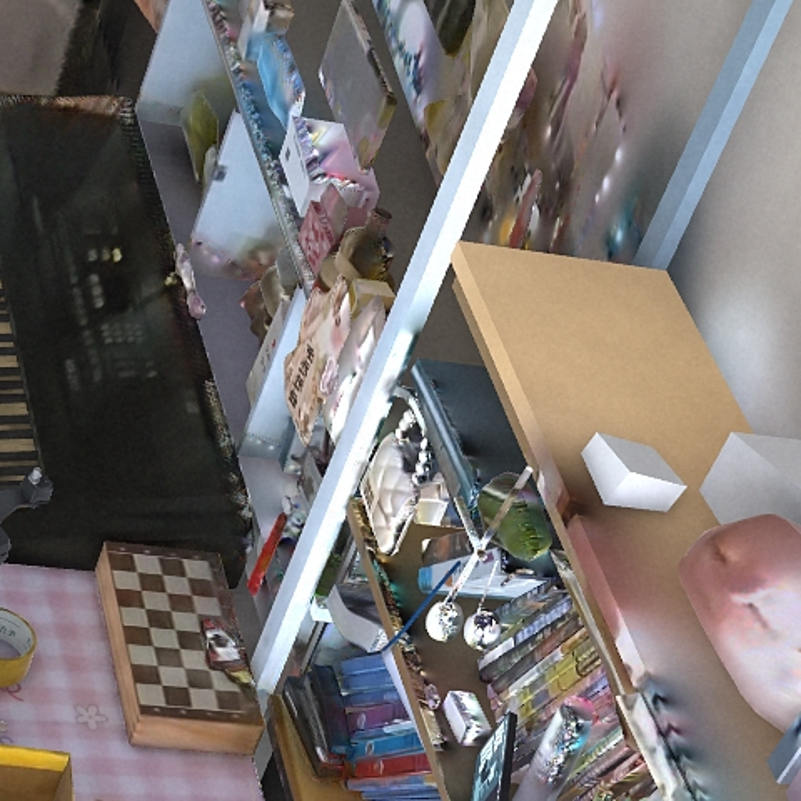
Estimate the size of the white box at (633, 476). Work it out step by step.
Actual size ≈ 9.0 cm
Edge pixels: (585, 463), (683, 490)
Apparent size = √((683 − 585)² + (490 − 463)²) = 102 px
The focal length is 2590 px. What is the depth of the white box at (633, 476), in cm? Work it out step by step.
Distance = focal length × actual size ÷ apparent size = 2590 × 9.0 ÷ 102 = 228.5 cm
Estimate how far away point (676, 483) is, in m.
2.230
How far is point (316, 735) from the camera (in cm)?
278.8
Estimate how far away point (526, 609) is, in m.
2.466
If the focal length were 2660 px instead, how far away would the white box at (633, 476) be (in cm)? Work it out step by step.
Distance = focal length × actual size ÷ apparent size = 2660 × 9.0 ÷ 102 = 234.7 cm
